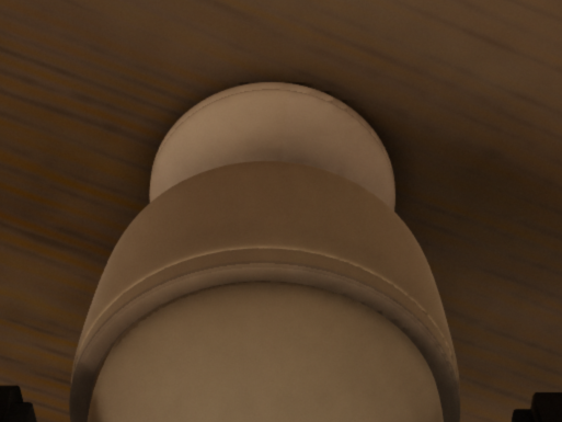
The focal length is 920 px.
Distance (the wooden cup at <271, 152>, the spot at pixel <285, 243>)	4.4 cm.
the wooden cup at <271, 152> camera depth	14.3 cm.
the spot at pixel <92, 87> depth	14.9 cm.
